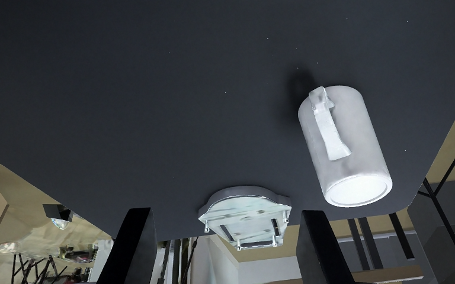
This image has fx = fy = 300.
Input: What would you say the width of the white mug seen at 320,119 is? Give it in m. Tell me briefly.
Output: I'd put it at 0.073 metres.
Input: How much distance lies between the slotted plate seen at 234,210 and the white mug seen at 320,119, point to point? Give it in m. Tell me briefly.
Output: I'd say 0.322 metres.
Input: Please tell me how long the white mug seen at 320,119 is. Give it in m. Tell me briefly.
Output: It's 0.140 metres long.
